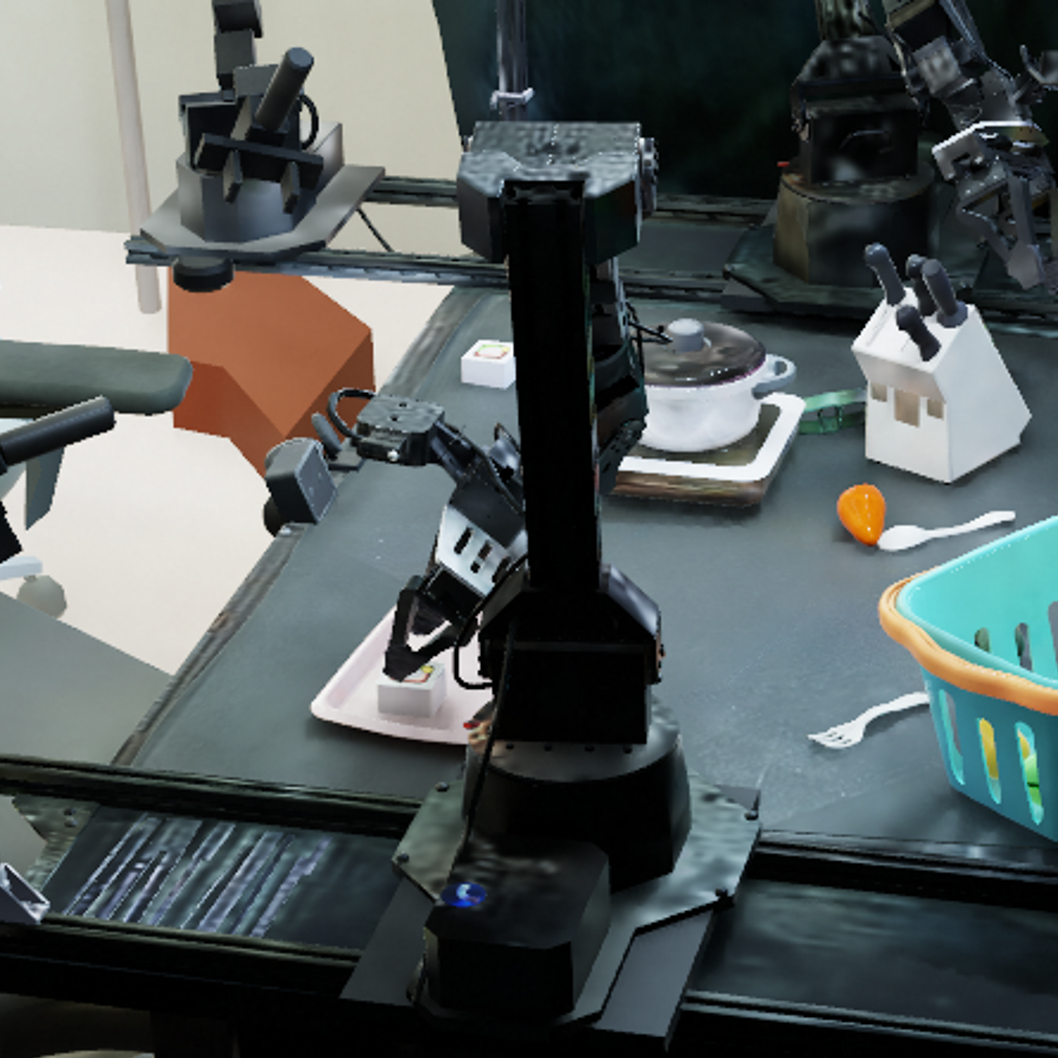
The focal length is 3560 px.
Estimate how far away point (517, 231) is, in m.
1.854
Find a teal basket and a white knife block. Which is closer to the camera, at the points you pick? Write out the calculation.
Teal basket: pixel (1021, 576), depth ~ 221.5 cm
White knife block: pixel (930, 429), depth ~ 255.8 cm
Comparison: 221.5 < 255.8
Answer: teal basket
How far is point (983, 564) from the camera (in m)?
2.193
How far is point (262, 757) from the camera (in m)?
2.260
